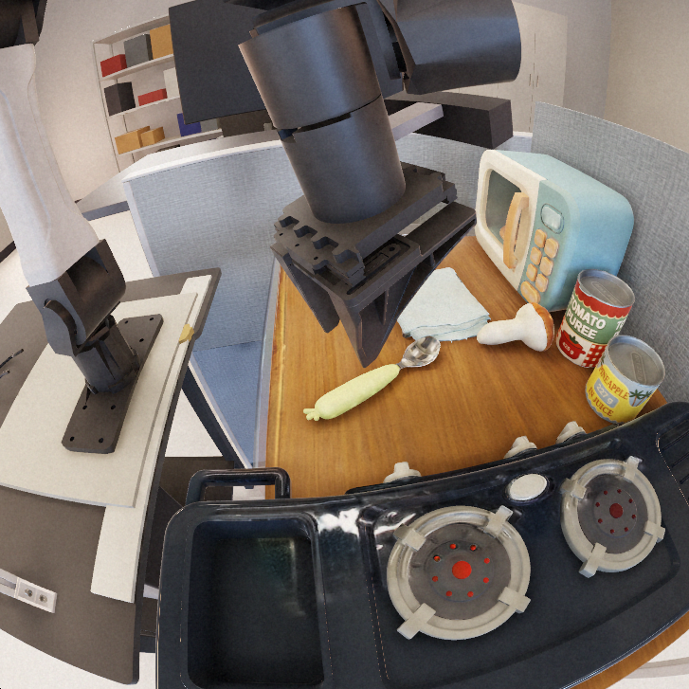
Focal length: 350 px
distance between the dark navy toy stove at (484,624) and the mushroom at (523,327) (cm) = 27
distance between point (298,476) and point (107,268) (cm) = 24
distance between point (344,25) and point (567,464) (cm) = 28
